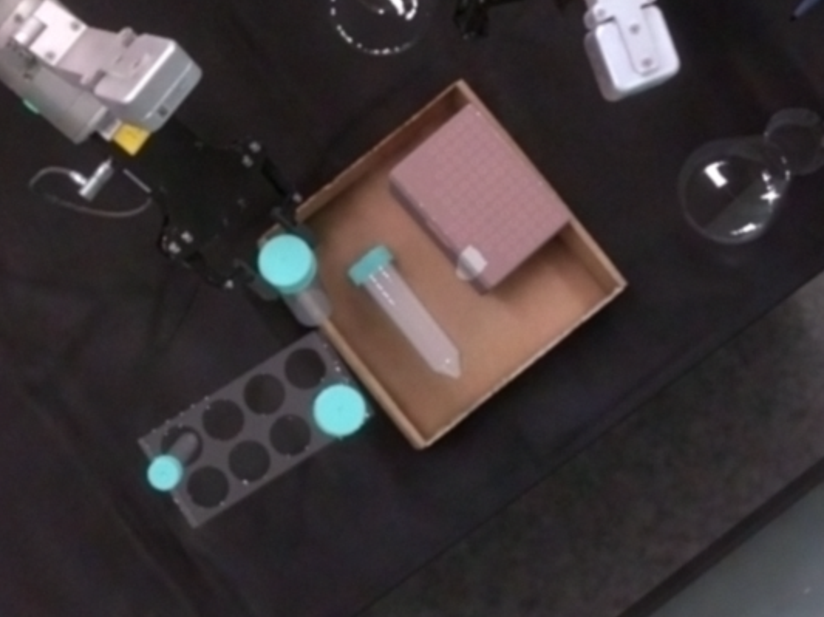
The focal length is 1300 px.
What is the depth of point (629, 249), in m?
1.04
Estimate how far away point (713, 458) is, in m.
1.79
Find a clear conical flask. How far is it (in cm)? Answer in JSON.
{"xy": [724, 187], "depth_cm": 97.2}
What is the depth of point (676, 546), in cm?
177.6
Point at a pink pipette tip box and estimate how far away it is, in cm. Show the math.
Position in the image: (472, 206)
Endpoints: (424, 142), (527, 259)
Span in pixels = √((527 - 424)² + (259 - 142)²) = 156 px
Real span ≈ 11.6 cm
Depth = focal length × real span / span in pixels = 1300 × 11.6 / 156 = 96.7 cm
